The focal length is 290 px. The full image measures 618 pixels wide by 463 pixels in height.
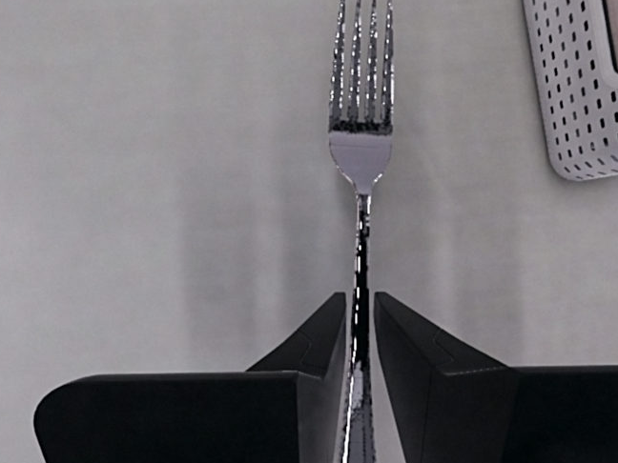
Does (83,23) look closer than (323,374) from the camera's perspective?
No

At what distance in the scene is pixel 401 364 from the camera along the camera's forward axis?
0.227 ft

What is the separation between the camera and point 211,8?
18.3 cm

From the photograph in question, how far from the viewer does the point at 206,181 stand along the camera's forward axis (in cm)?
18.3

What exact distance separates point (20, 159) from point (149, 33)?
0.103 m

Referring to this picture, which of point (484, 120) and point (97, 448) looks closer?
point (97, 448)

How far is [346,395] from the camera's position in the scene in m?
0.099

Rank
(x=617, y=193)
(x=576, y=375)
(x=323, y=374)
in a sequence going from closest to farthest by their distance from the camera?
(x=576, y=375), (x=323, y=374), (x=617, y=193)

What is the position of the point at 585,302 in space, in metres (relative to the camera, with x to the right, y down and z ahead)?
(0.176, 0.045, 0.152)

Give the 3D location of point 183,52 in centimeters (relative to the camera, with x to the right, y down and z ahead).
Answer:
(-6.7, -10.4, 18.5)

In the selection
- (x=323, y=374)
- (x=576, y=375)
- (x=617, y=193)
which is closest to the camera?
(x=576, y=375)

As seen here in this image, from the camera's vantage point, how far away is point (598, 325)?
0.151 meters

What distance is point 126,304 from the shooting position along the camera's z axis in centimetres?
18.8

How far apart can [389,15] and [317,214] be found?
0.102 meters

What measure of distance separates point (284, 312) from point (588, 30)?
0.698 feet

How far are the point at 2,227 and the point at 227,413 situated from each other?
0.751 feet

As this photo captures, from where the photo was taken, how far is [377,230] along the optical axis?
16.9 cm

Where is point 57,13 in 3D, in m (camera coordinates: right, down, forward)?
(-0.136, -0.125, 0.195)

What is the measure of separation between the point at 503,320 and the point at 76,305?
0.253 meters

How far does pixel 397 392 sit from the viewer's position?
0.073 m

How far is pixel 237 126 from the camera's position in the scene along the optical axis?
7.12 inches

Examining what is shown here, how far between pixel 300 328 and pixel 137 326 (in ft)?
0.494

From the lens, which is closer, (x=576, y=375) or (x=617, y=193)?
(x=576, y=375)
